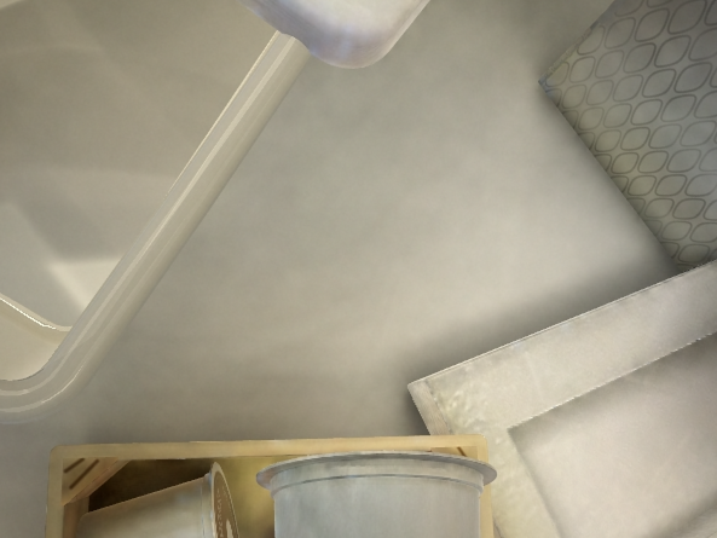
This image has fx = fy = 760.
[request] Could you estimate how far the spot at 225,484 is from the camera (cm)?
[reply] The spot at 225,484 sits about 26.7 centimeters away.
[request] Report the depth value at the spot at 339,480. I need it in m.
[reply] It's roughly 0.141 meters from the lens.
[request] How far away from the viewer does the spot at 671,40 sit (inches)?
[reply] The depth is 10.9 inches.
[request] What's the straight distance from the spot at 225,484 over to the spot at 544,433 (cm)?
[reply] I'd say 12.5 centimeters.
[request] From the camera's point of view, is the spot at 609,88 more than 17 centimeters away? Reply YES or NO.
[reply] YES
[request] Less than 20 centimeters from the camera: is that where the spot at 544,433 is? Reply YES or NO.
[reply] NO
